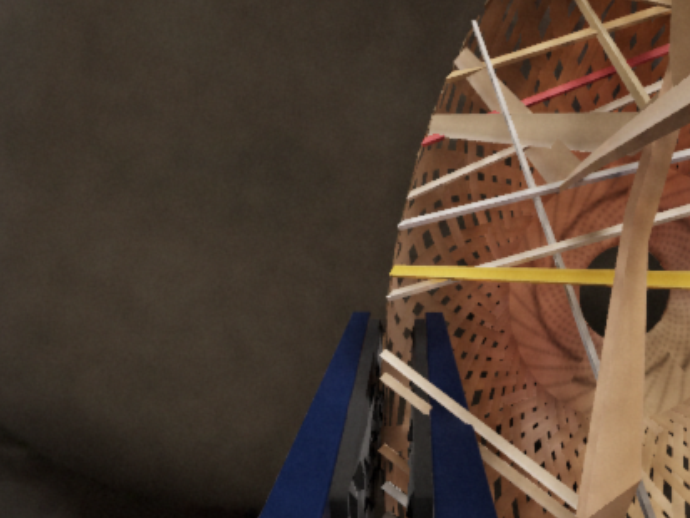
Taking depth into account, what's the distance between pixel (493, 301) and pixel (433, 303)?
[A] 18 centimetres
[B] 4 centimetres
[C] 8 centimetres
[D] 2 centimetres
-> B
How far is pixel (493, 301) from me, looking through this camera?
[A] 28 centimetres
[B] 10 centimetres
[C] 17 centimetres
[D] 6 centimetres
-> C
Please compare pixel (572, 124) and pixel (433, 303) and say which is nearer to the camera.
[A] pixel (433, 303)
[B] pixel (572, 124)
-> B
